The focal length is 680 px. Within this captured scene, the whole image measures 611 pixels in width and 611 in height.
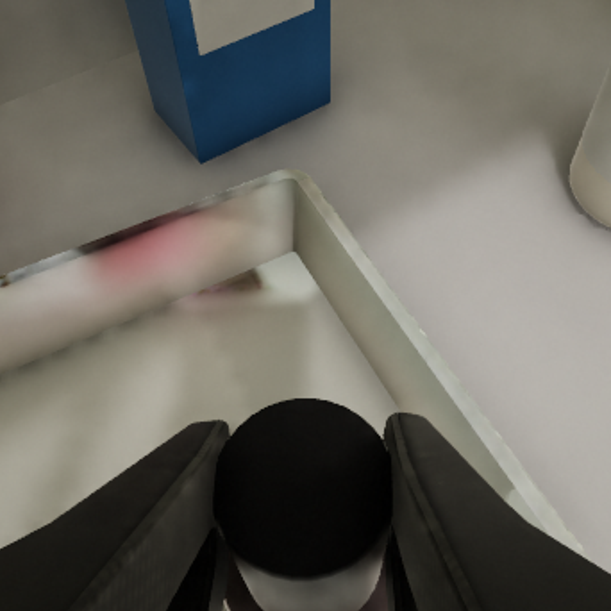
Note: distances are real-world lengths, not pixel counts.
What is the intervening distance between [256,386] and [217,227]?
2.01 inches

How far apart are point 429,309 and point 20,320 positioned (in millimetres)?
128

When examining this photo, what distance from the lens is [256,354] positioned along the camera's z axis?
216 mm

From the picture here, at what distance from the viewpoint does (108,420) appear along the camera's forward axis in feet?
0.68

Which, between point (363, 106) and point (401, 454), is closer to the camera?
point (401, 454)

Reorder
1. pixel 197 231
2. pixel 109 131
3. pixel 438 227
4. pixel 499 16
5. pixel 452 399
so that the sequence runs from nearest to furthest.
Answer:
pixel 452 399, pixel 197 231, pixel 438 227, pixel 109 131, pixel 499 16

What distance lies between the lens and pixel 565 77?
11.55 inches

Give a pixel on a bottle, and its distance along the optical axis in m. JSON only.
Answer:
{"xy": [315, 485], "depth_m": 0.079}

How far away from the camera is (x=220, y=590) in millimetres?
85

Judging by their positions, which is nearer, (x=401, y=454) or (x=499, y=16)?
(x=401, y=454)

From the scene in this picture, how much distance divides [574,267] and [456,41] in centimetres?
13.4

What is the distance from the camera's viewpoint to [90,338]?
8.73 inches

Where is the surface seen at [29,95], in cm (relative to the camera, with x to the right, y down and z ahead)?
(-11.9, -9.1, 29.5)

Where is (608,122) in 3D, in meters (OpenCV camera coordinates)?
(0.100, -0.061, 0.218)

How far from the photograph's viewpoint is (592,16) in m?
0.32

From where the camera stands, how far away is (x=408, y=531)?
6.5cm

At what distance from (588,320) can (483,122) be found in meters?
0.10

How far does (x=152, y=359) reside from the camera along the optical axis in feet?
0.71
